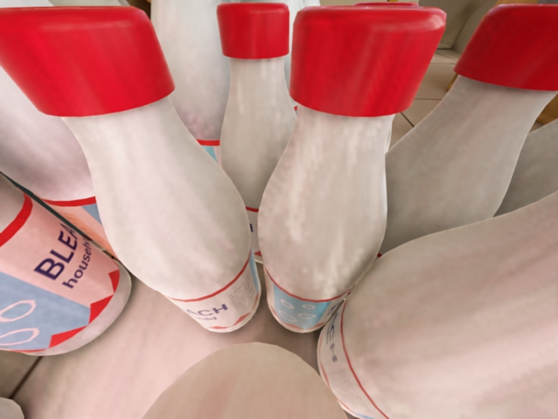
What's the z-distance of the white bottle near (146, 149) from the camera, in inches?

1.9 in

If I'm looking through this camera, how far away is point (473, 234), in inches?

1.6 in

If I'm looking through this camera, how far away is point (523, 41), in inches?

1.8 in

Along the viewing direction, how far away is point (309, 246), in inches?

2.4 in

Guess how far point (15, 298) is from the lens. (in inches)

3.6 in

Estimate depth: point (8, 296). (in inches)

3.5 in

